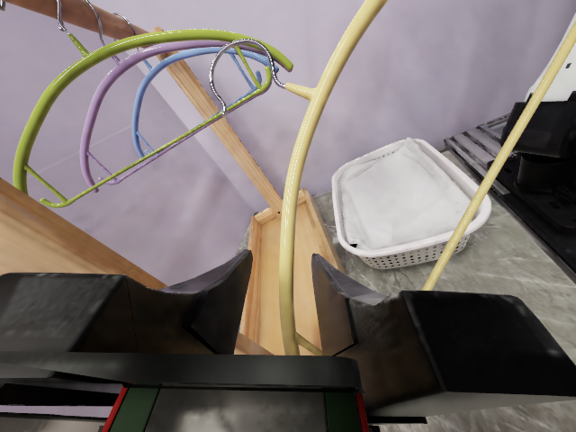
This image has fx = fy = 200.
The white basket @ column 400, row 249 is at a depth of 30.9 centimeters.
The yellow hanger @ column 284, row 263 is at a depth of 13.6 centimeters.
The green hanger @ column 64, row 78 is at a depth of 22.4 centimeters.
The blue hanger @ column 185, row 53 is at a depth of 32.8 centimeters.
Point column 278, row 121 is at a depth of 60.8 centimeters.
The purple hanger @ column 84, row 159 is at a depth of 34.5 centimeters.
